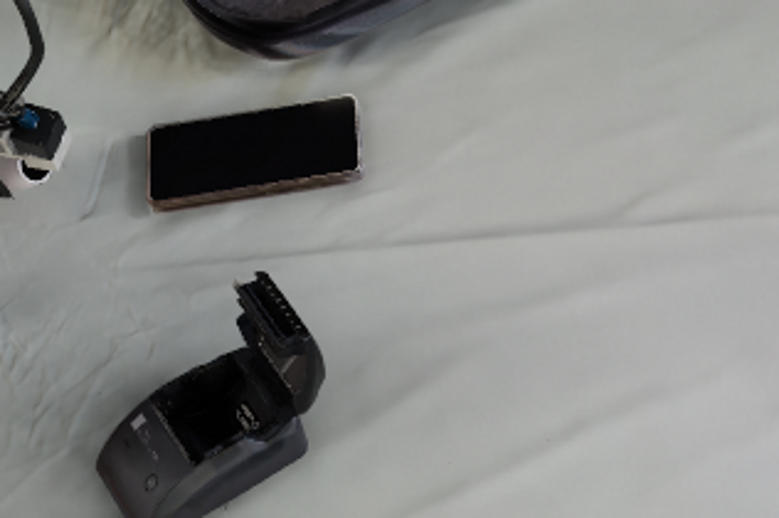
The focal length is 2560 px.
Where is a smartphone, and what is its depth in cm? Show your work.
Pixel: (205, 176)
Edges: (145, 171), (361, 137)
Size in pixels = sqrt((361 - 145)^2 + (171 - 137)^2) = 219 px
Actual size ≈ 16.8 cm
Distance = focal length * actual size / size in pixels = 2560 * 16.8 / 219 = 196.4 cm
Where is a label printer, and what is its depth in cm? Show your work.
Pixel: (228, 408)
Edges: (175, 378), (285, 468)
Size in pixels = sqrt((285 - 175)^2 + (468 - 378)^2) = 142 px
Actual size ≈ 9.9 cm
Distance = focal length * actual size / size in pixels = 2560 * 9.9 / 142 = 178.5 cm
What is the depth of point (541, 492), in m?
1.73
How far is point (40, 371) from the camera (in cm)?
186.5
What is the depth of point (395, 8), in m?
2.02
